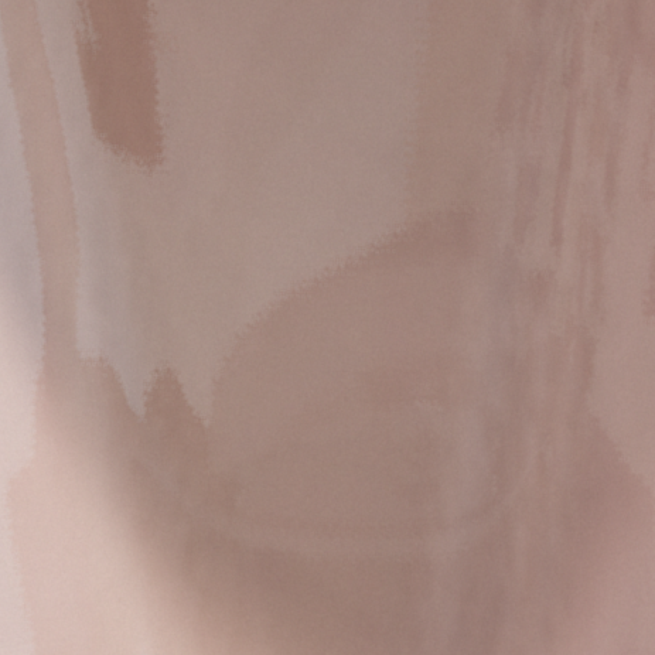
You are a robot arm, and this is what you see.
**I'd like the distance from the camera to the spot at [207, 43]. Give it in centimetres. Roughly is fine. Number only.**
4

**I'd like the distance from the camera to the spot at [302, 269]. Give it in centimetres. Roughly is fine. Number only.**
4

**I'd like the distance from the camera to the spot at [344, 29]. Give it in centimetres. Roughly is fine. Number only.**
4

